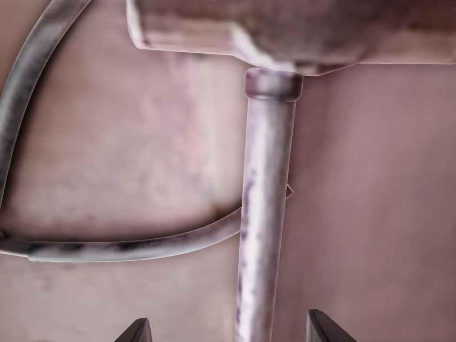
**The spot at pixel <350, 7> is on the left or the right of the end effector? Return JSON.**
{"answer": "right"}

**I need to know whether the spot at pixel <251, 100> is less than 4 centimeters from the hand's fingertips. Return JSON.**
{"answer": false}

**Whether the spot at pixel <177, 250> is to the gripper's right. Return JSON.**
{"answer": false}

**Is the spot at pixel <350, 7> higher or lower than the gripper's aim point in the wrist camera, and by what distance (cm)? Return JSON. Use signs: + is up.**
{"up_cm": 8.9}

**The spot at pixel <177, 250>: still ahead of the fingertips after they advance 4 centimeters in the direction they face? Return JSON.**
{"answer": true}

